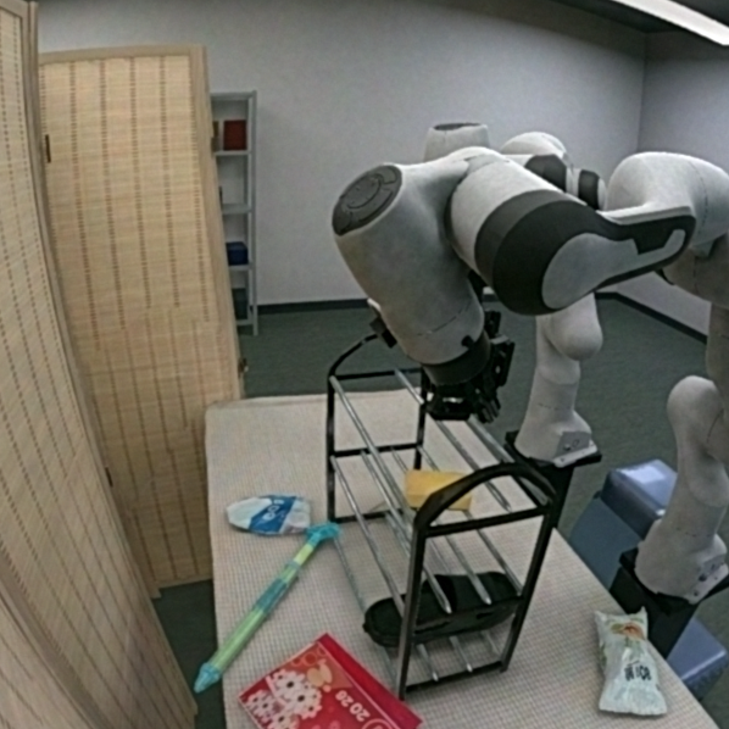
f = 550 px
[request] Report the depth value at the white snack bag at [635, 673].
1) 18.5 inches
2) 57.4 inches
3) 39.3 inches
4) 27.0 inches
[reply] 4
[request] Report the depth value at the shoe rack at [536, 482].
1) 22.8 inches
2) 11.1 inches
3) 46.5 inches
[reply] 1
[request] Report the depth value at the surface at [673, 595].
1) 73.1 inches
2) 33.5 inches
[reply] 2
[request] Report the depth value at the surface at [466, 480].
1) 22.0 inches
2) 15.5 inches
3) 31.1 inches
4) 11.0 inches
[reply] 1
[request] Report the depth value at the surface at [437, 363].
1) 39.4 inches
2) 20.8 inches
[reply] 2
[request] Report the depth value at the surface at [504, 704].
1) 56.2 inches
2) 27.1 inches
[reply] 2
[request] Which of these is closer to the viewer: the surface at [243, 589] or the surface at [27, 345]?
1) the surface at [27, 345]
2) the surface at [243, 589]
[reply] 1
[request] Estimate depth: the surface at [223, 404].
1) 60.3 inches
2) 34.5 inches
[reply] 1
